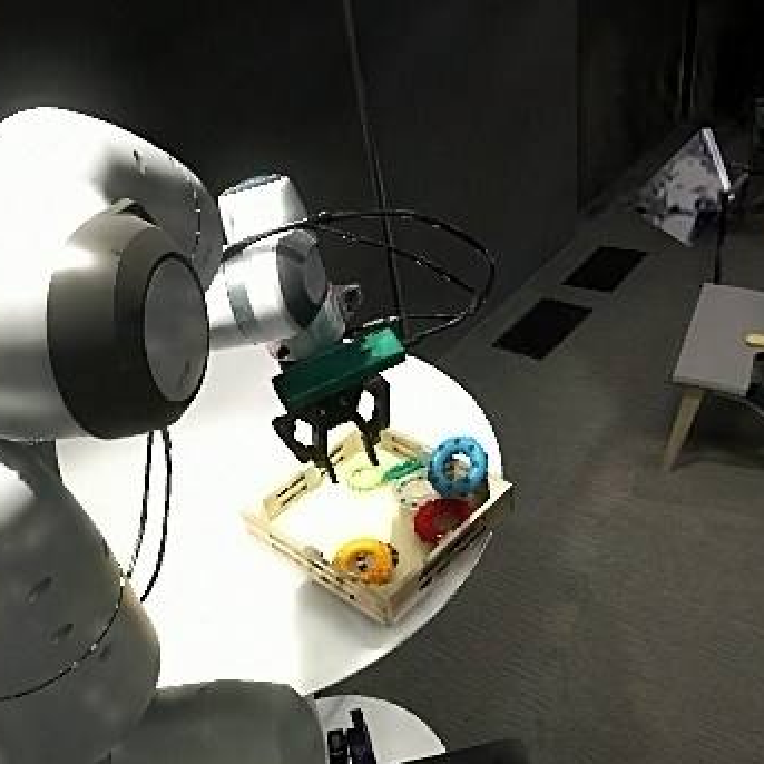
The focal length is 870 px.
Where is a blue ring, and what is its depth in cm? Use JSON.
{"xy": [464, 446], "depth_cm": 128.8}
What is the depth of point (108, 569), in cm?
45.1
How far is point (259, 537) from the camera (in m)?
1.304
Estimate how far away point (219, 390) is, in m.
1.662
